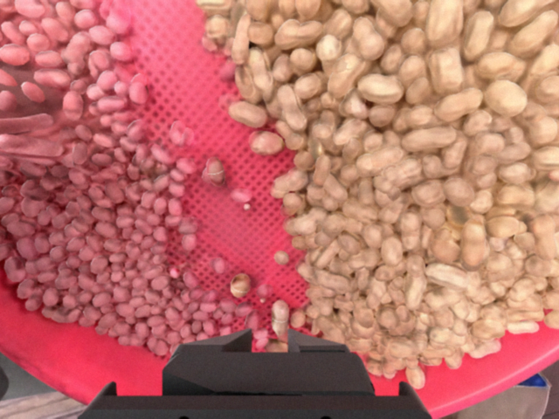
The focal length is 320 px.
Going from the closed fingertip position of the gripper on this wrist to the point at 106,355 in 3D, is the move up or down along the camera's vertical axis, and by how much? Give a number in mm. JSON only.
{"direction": "down", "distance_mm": 37}

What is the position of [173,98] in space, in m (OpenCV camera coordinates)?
(-0.070, -0.073, 0.215)

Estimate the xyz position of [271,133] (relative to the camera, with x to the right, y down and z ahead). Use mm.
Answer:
(-6, -52, 223)

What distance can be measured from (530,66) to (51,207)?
0.297 m

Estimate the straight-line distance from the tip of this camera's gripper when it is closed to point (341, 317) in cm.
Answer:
9.4

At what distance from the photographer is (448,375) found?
0.910 feet

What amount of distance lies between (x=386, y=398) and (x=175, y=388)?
0.222 ft

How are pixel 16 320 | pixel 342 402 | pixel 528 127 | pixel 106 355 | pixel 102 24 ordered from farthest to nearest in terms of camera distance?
pixel 106 355
pixel 16 320
pixel 102 24
pixel 528 127
pixel 342 402

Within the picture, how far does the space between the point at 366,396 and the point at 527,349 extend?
0.243 meters

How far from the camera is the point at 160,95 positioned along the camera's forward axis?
0.703ft

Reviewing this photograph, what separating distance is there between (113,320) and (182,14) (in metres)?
0.221

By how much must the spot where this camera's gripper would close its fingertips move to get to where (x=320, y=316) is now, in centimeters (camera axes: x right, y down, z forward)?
(4.1, 1.4, 8.3)

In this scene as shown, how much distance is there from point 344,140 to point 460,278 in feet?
0.365

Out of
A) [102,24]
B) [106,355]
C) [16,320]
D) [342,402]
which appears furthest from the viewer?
[106,355]

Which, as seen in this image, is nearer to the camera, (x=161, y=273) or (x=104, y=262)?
(x=104, y=262)

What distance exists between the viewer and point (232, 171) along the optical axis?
0.237 meters

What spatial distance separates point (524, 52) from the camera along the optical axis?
15.6 cm

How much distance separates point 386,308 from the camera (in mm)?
247

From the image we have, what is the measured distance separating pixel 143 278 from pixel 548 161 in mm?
269

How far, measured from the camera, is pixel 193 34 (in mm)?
202

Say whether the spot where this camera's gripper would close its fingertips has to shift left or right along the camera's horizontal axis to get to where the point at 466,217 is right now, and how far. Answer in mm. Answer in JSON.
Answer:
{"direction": "right", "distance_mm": 122}

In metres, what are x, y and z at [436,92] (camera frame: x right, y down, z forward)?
(0.085, -0.064, 0.175)

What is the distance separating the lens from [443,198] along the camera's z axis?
0.635 ft

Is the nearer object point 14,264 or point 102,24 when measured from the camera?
point 102,24

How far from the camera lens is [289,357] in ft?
0.381

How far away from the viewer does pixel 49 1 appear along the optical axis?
189 mm

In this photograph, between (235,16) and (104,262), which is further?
(104,262)
